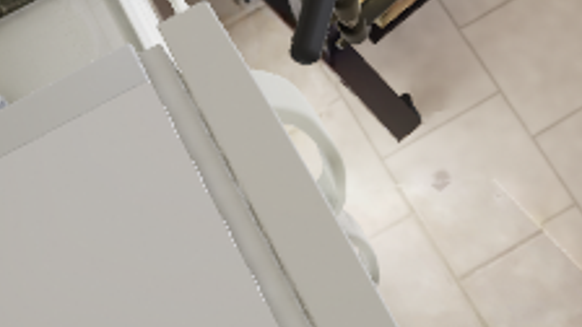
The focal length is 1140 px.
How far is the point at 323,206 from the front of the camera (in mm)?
874

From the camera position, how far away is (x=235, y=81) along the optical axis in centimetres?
92.0

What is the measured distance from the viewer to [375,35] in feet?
8.122

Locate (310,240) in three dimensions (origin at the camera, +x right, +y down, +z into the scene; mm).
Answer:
(15, 58, 867)

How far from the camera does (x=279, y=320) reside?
0.857 meters

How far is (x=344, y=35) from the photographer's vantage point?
130.7 cm

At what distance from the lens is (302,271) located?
860 mm

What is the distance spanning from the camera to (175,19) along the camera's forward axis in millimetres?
946

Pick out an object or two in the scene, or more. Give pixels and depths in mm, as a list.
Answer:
- freezer door (300, 234): 870 mm

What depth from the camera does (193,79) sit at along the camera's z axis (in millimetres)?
926

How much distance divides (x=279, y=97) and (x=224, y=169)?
0.495ft

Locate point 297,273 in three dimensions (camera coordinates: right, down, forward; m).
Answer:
(0.005, 0.083, 0.860)
